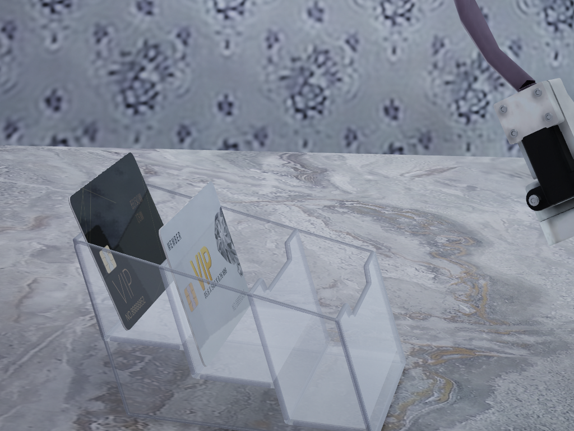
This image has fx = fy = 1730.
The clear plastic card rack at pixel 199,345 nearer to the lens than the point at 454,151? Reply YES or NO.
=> YES.
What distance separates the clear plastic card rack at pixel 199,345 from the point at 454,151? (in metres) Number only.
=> 0.609
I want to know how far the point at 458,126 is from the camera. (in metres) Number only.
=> 1.206
